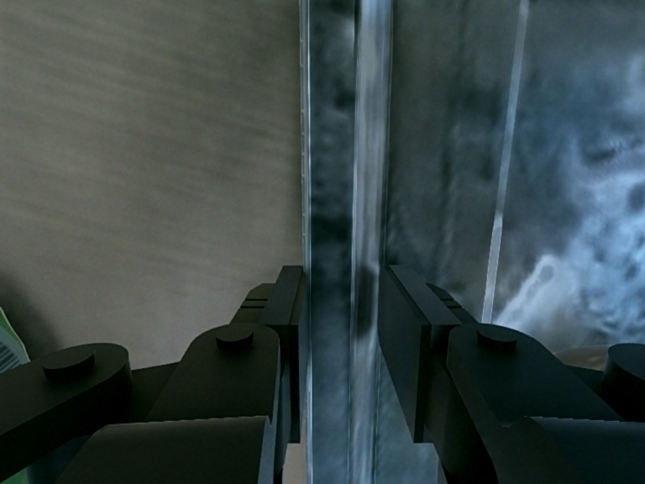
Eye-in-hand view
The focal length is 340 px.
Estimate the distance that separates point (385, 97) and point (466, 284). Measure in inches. 2.2 inches
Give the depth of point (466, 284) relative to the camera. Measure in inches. 3.9 inches
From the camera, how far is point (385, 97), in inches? 3.2 inches
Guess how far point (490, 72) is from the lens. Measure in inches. 3.4 inches
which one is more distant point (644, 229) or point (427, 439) point (644, 229)
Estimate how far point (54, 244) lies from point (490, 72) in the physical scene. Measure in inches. 5.3 inches
